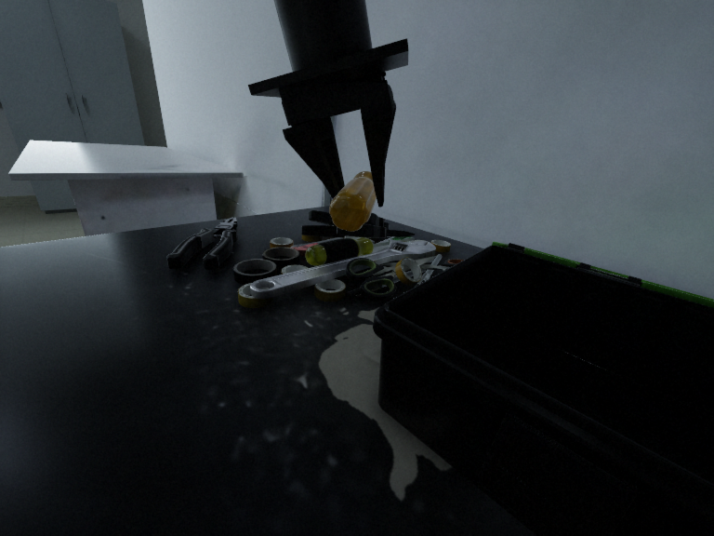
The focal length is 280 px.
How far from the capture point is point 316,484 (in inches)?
5.83

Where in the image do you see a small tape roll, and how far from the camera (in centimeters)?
[242,294], 29.1 centimeters

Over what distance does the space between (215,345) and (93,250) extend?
0.286 meters

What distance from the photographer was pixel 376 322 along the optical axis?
16.0 centimetres

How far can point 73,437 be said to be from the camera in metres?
0.158

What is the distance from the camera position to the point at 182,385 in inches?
7.71

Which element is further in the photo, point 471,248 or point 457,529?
point 471,248

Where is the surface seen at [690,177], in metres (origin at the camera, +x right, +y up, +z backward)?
(0.416, 0.113, -0.353)

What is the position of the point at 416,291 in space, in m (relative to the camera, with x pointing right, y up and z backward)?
(0.040, -0.016, -0.190)

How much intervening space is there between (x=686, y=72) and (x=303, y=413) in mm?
557

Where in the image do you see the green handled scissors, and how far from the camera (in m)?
[382, 280], 0.340 m

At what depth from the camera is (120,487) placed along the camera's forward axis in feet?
0.456

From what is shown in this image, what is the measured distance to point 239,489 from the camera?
0.469 ft

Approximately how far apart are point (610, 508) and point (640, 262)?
453 mm

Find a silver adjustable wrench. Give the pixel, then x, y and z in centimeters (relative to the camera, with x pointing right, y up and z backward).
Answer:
(313, 277), at (-4.8, -1.1, -31.5)

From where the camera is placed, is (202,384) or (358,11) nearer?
(358,11)

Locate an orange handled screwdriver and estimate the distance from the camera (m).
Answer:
[351, 199], 0.183 m

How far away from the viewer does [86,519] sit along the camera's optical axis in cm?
12.7

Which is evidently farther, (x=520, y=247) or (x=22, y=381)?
(x=520, y=247)

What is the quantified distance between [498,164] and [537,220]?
0.381ft

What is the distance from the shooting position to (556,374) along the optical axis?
23.7cm
